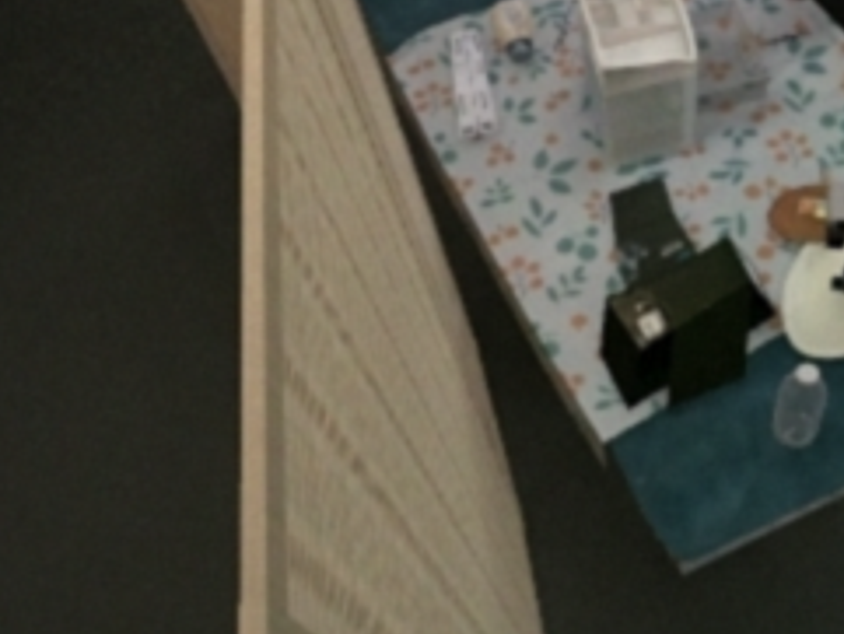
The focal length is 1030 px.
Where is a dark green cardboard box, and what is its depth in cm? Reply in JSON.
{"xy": [681, 338], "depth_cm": 156.1}
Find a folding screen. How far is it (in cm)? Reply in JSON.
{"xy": [379, 488], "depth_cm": 84.7}
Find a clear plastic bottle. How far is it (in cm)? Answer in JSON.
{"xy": [803, 425], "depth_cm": 145.3}
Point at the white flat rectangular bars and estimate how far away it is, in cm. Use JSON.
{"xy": [474, 110], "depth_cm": 193.5}
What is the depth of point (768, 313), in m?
1.612
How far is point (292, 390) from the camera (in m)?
0.654
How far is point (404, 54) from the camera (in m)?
2.061
